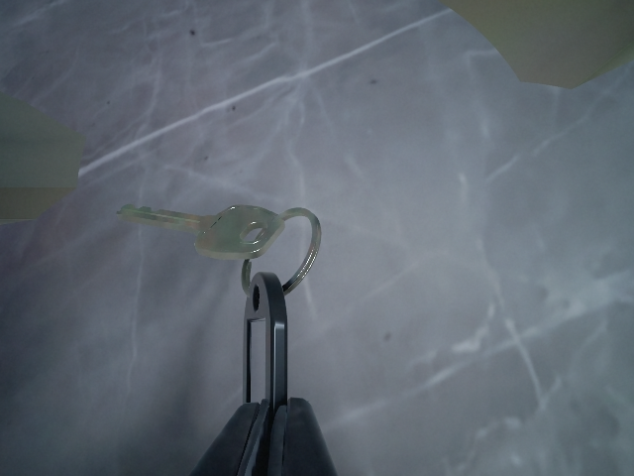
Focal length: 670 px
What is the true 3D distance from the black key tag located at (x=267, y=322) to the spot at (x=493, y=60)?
~113mm.
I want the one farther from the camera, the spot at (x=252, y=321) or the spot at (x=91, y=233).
The spot at (x=91, y=233).
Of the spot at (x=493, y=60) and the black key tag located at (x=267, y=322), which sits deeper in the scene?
The spot at (x=493, y=60).
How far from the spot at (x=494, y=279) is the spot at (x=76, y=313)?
~103mm.
